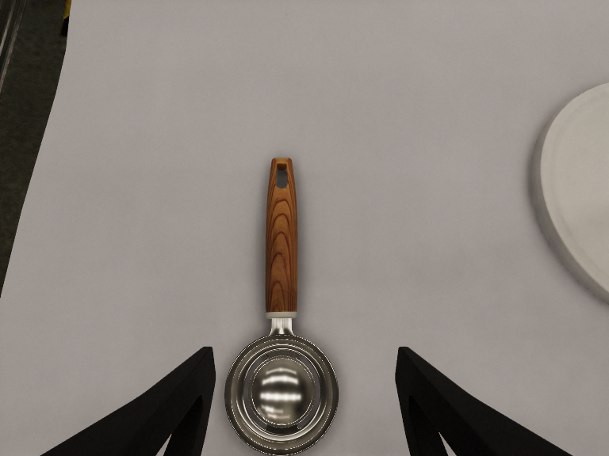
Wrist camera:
**Question:** Roughly how far is the kitchen utensil at pixel (269, 397) from the surface at (129, 95) in the actual scene? A rough figure will do.
**Answer:** around 27cm

**Question:** how much behind the kitchen utensil at pixel (269, 397) is the surface at (101, 151)
A rough figure will do.
**Answer:** around 5cm

**Question:** what depth is the surface at (129, 95) at
A rough figure will do.
**Answer:** around 30cm

**Question:** What's the distance between the surface at (9, 304) and the surface at (557, 109)? A rough figure will do.
**Answer:** around 46cm

**Question:** Which one's nearer, the surface at (557, 109) or the surface at (158, 311)?
**Answer:** the surface at (158, 311)

**Question:** distance from camera to the surface at (297, 455)? A rough figure will do.
**Answer:** around 23cm

**Question:** Please report the distance between the lens and the surface at (525, 381). A rough figure will do.
**Answer:** around 24cm

**Question:** Say the depth of the surface at (9, 304). A rough figure will do.
**Answer:** around 25cm

